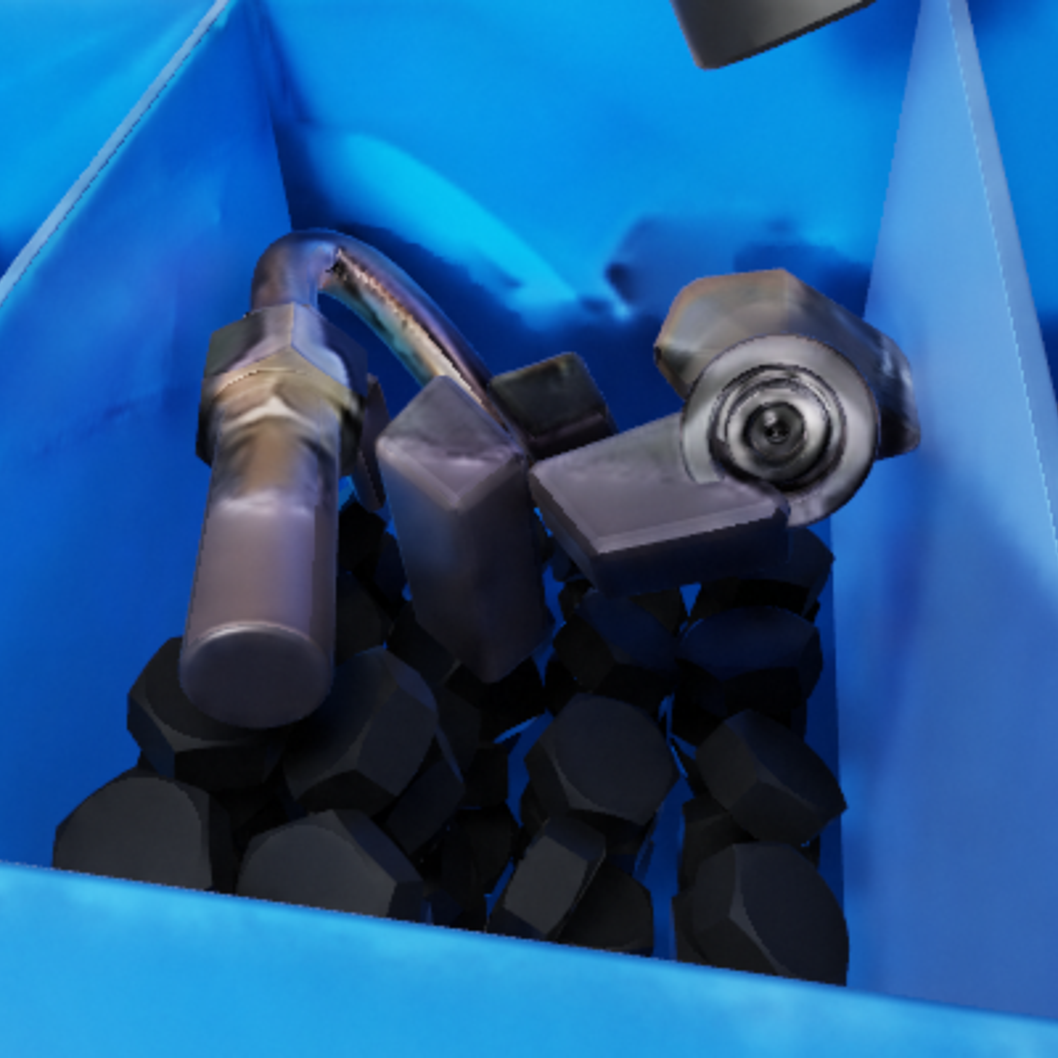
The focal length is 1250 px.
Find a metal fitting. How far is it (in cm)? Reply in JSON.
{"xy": [644, 519], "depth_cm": 15.1}
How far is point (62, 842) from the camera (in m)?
0.144
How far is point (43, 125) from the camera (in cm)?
23.3
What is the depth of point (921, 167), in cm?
17.4
